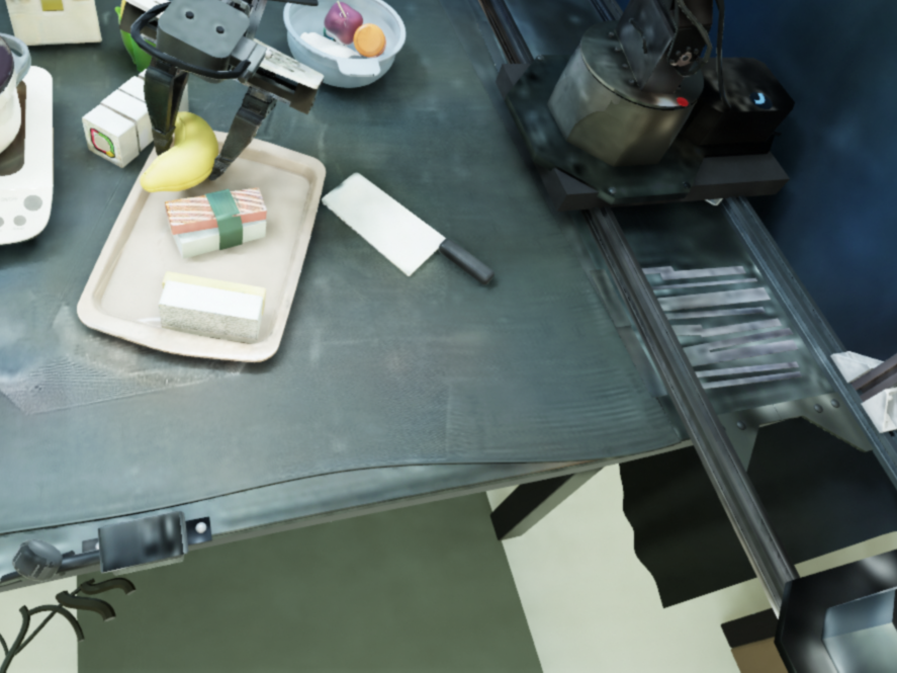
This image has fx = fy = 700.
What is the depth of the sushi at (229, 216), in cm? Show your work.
Real size: about 7.6 cm
Edges: (171, 230), (266, 208)
Size in pixels = sqrt((266 - 171)^2 + (230 - 208)^2) = 98 px
Depth = focal length * real size / size in pixels = 700 * 7.6 / 98 = 54.3 cm
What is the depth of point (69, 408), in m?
0.484
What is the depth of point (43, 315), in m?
0.518
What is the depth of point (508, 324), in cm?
60.5
